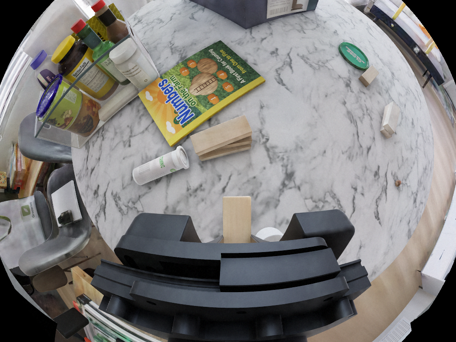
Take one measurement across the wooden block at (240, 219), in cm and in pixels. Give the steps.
True size: about 2.5 cm
Endpoints: (223, 219), (251, 219)
Apparent size = 251 - 223 = 28 px
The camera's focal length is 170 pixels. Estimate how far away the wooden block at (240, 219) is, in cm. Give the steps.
Distance = focal length * true size / apparent size = 170 * 2.5 / 28 = 15.2 cm
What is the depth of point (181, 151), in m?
0.23
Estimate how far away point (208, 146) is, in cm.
20.2
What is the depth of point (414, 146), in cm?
21.3
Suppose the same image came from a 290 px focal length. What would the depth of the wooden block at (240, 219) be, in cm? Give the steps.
Distance = focal length * true size / apparent size = 290 * 2.5 / 28 = 25.9 cm
